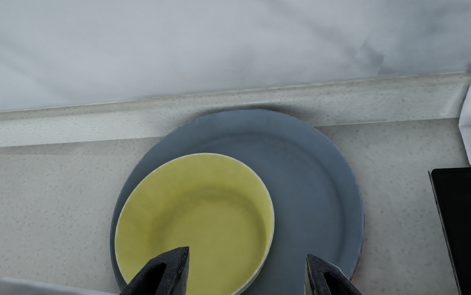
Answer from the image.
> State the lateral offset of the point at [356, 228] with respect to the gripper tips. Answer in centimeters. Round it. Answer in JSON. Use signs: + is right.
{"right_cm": 9}
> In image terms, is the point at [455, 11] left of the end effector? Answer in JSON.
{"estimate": false}
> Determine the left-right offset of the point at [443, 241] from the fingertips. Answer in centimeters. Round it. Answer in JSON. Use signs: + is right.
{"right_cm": 16}
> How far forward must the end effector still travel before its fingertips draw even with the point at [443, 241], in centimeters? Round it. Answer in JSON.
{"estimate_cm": 18}
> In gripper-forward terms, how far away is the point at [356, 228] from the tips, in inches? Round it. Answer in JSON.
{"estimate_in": 6}
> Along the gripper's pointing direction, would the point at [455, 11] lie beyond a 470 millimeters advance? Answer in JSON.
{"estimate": false}
